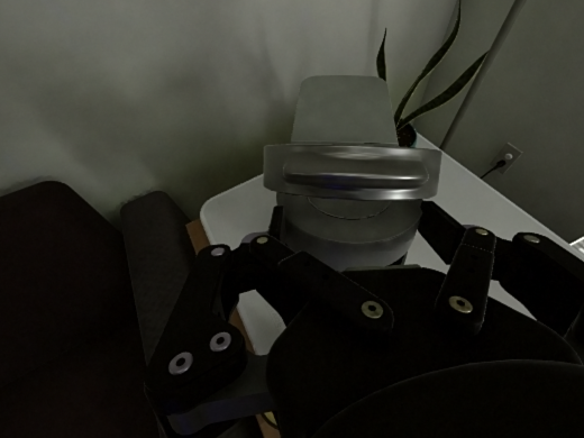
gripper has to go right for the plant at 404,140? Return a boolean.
true

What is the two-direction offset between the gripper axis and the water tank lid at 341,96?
right: 19 mm, then up: 69 mm

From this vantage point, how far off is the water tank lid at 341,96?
296 mm

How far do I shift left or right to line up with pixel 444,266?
right: 237 mm

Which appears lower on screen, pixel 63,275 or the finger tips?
pixel 63,275

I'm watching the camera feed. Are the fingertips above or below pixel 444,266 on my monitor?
above

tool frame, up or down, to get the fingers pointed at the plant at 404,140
down

